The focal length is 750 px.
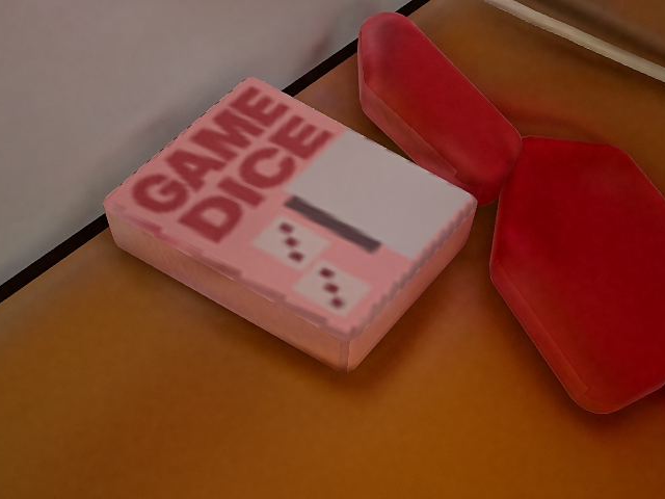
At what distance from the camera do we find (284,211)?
168 millimetres

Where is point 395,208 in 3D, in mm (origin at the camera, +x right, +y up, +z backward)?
(14, 9, -170)

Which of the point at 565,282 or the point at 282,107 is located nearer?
the point at 565,282

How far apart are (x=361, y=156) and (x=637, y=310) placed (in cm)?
7.0

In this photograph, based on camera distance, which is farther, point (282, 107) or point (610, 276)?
point (282, 107)

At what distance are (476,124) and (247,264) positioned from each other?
0.071 m

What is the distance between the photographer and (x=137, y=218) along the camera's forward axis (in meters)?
0.165

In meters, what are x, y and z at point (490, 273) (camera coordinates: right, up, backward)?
(0.037, -0.006, -0.174)

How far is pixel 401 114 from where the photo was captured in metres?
0.192

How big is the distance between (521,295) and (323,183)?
5.1 centimetres

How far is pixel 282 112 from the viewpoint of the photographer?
18.6 centimetres

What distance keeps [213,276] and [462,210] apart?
0.188ft

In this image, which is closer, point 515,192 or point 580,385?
point 580,385

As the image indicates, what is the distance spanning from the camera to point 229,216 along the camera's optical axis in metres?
0.166

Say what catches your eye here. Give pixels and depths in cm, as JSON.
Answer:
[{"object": "red plastic toy", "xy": [608, 260], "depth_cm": 16.9}, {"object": "pink small box", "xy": [372, 235], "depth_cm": 16.5}]

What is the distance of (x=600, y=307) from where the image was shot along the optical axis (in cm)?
16.1

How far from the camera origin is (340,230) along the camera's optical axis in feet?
0.542

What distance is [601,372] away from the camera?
0.152 metres
